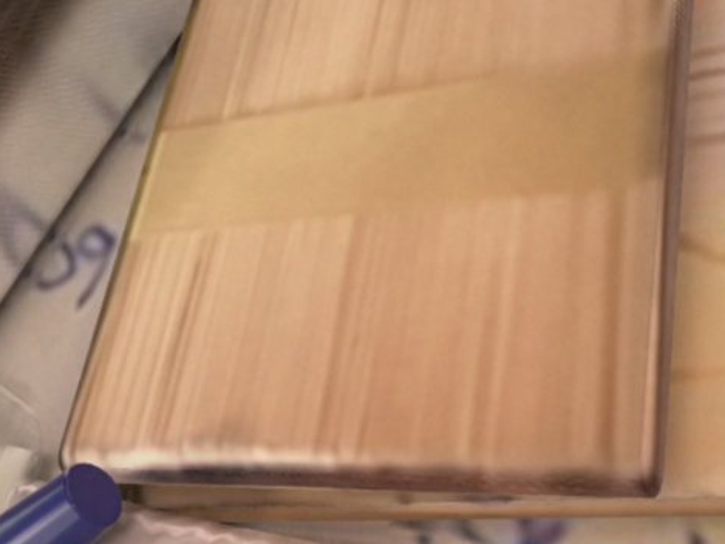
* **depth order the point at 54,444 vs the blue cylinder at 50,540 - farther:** The point at 54,444.
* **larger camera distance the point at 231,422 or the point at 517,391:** The point at 231,422.
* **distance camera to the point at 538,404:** 16 cm.
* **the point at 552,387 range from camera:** 16 cm.
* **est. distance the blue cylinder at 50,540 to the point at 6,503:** 4 cm.
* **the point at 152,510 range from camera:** 20 cm.
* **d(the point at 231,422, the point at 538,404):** 5 cm.
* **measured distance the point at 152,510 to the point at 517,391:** 7 cm.
